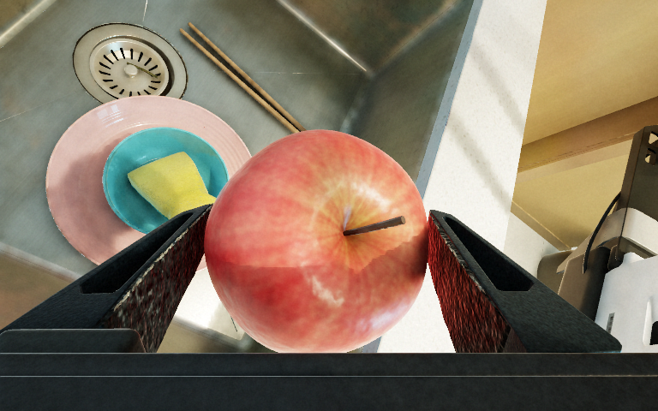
point (x=99, y=179) depth from viewpoint	342 mm.
the red apple seen at (x=343, y=257) depth (from camera)	89 mm.
lens-to-sink drain strainer seen at (x=109, y=60) distance	388 mm.
the sink drain strainer seen at (x=109, y=60) / the red apple seen at (x=343, y=257) distance	436 mm.
deeper object, point (x=552, y=405) vs point (x=347, y=307)	Point (x=347, y=307).
